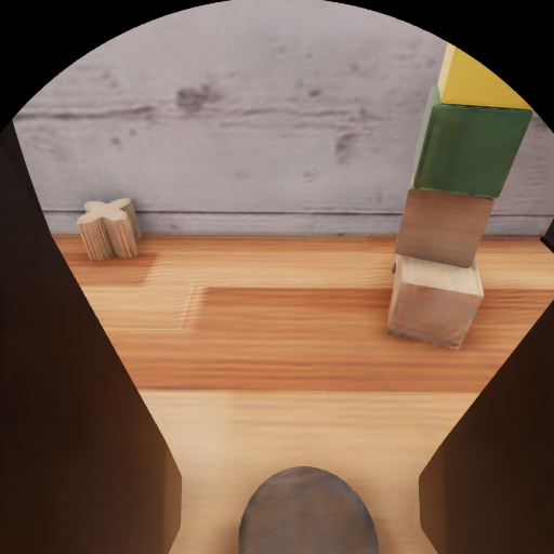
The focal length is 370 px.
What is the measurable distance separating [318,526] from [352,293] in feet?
0.38

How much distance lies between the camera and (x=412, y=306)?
14.3cm

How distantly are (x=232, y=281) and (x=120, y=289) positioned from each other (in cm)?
5.5

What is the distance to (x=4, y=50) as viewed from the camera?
0.01 m

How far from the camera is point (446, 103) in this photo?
113 millimetres

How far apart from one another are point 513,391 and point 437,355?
9.9cm

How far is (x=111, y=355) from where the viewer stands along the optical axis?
5.4 cm

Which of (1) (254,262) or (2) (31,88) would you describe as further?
(1) (254,262)

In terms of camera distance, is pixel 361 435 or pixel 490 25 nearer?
pixel 490 25

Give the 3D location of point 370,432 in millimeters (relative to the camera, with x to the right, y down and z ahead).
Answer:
(31, 52, 122)

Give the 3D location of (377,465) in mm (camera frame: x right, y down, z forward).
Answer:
(31, 59, 114)

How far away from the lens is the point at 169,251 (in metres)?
0.20

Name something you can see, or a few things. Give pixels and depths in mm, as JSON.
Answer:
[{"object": "wooden cross-shaped block", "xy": [108, 233], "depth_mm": 193}, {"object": "plain wooden cube", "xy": [452, 231], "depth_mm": 136}, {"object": "green cube", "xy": [465, 162], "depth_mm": 120}]

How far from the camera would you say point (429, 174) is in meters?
0.13

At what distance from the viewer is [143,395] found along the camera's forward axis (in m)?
0.13

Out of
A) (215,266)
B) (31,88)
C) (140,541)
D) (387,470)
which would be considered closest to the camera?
(31,88)

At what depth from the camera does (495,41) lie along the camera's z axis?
14 millimetres

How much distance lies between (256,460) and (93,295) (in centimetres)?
11.3
